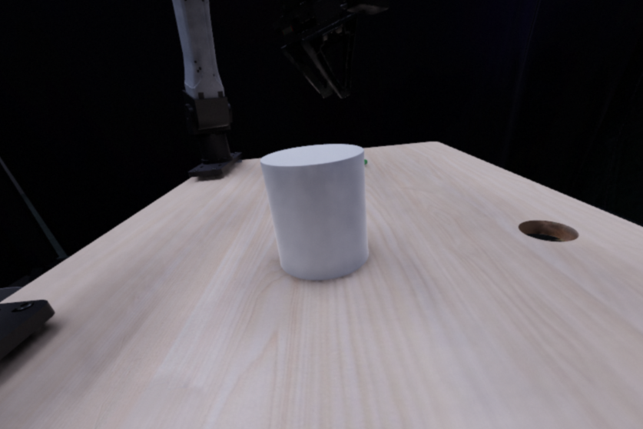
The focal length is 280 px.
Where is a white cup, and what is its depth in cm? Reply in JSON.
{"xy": [328, 201], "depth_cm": 20.7}
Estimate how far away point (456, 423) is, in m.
0.131
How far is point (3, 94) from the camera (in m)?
1.326
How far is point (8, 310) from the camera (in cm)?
20.9
